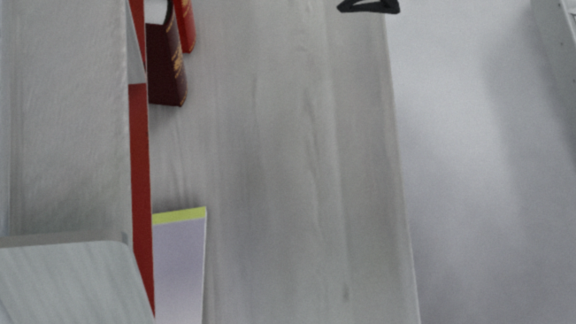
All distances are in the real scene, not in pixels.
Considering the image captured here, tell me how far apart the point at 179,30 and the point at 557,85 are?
39.08 inches

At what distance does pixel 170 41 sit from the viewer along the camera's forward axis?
78.04 inches

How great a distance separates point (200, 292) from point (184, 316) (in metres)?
0.04

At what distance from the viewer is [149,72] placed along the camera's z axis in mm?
2063

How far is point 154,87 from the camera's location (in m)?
2.10

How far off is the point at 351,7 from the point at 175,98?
0.31 metres

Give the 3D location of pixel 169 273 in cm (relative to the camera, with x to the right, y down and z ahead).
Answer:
(-16.0, 15.0, 201.5)

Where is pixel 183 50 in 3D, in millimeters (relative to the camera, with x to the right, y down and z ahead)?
(-153, -164, 2177)

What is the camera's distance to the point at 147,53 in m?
2.02

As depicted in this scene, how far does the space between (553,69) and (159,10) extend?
1132 mm

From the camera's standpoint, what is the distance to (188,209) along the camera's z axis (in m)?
2.05

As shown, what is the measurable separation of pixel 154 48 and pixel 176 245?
0.27m

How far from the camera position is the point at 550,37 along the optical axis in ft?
9.32

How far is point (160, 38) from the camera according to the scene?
197.3 cm

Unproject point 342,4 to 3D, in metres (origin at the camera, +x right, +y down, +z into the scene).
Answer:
(0.072, -0.207, 1.971)

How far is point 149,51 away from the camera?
2010 mm

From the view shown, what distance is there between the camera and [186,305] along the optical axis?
1996mm
